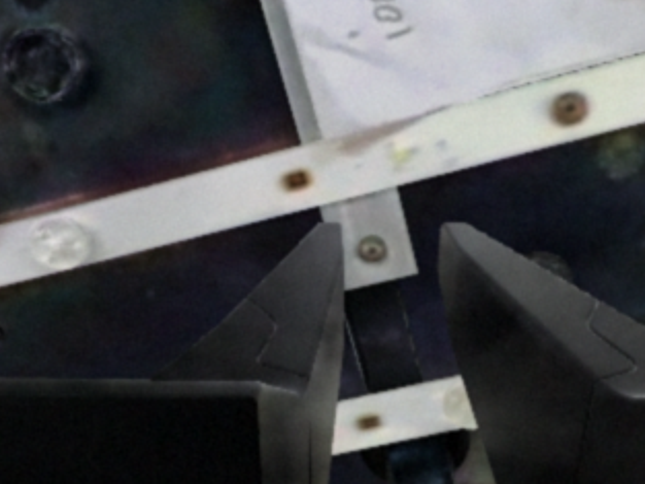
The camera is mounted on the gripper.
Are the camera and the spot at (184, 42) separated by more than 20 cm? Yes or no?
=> no
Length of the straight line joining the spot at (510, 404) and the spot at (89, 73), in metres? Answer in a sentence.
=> The Euclidean distance from the spot at (510, 404) to the spot at (89, 73) measures 0.127 m.
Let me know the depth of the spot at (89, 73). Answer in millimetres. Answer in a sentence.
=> The depth of the spot at (89, 73) is 152 mm.
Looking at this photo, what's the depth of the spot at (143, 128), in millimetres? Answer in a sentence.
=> The depth of the spot at (143, 128) is 157 mm.
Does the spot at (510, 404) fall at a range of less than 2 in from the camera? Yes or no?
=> no
